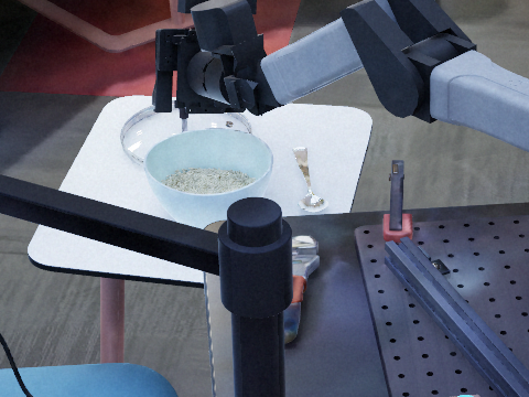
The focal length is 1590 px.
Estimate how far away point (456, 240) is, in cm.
156.9
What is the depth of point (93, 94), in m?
3.417
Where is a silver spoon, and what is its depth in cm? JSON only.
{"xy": [314, 203], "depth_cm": 189.9}
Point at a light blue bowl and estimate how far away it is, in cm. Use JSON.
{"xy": [244, 157], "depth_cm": 190.3}
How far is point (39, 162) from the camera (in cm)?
318.5
